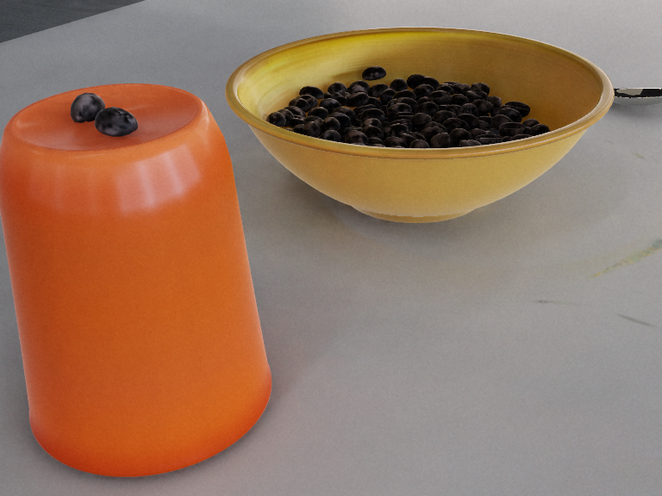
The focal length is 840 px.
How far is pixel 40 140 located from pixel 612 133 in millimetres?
301

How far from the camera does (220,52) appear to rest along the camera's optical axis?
1.797 feet

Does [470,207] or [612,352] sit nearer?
[612,352]

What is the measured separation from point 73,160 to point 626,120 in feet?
1.06

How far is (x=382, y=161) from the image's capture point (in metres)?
0.28

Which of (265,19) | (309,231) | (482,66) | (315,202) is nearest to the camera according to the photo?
(309,231)

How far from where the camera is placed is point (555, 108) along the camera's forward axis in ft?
1.17

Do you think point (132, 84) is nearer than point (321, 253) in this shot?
Yes

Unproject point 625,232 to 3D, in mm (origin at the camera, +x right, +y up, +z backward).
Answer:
(114, 6, -326)

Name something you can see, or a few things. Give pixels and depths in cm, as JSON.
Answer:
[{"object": "dark bean", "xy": [115, 127], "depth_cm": 19.3}]

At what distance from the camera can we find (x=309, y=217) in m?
0.34

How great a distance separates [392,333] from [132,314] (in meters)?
0.10

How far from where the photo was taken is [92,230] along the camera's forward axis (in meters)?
0.19

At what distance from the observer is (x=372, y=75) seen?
0.39 m

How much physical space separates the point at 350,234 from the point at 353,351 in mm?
76

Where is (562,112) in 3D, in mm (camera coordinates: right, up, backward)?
(96, 56, -350)

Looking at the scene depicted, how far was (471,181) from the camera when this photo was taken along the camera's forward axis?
289 millimetres

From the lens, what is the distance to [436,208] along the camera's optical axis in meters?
0.31
